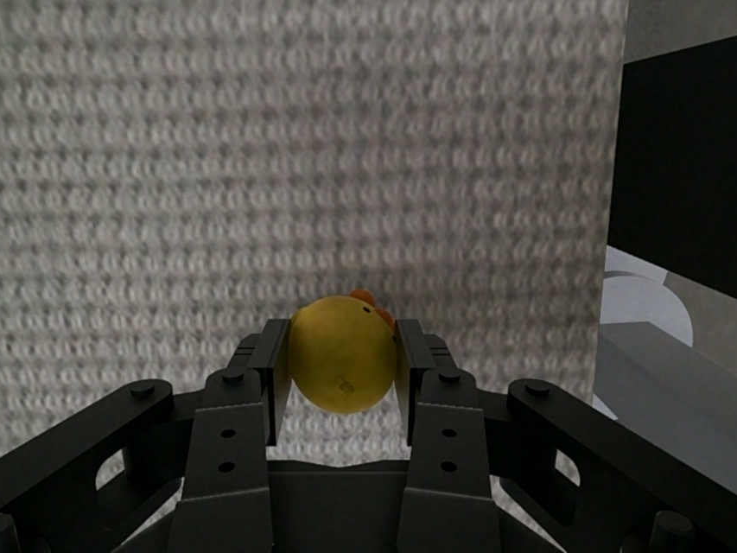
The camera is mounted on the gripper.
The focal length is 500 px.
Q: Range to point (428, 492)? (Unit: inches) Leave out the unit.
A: 2.7
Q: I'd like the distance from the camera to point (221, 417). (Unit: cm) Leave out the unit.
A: 8.8
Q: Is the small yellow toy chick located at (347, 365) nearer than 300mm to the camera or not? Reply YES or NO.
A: YES
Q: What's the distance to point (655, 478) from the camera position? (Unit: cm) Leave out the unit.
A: 8.3
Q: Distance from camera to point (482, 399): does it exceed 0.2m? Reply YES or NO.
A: NO
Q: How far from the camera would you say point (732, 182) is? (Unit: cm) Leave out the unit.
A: 28.5
